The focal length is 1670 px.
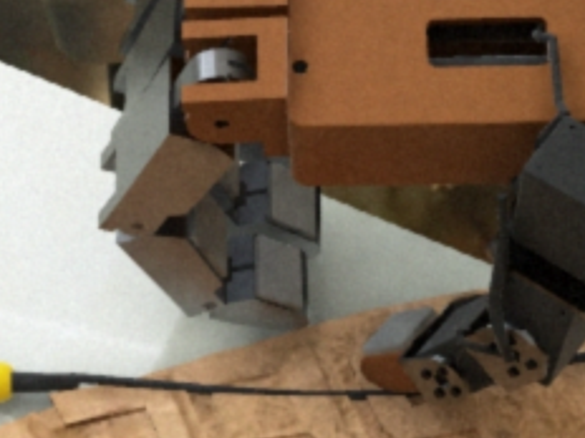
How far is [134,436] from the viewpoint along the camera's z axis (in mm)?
604

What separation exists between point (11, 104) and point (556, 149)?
1.109 ft

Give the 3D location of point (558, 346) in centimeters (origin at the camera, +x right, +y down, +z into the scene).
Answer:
(8.2, 4.0, 52.9)

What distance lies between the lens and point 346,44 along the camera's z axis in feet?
1.724

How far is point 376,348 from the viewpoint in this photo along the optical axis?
606 mm

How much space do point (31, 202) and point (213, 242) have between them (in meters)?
0.135

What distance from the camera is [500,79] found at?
1.695 ft

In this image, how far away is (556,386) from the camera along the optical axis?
623 mm

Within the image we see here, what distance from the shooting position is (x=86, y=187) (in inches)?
28.11

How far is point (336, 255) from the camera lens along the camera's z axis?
0.682 meters

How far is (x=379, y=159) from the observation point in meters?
0.526

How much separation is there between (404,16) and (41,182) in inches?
9.46

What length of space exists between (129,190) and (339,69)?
84 millimetres

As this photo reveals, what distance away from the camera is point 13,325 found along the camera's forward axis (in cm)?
65.2

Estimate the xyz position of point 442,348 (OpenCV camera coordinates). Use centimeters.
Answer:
(5.1, 4.4, 57.5)

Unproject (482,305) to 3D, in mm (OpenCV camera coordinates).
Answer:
(64, 30, 576)

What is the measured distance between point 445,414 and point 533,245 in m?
0.114
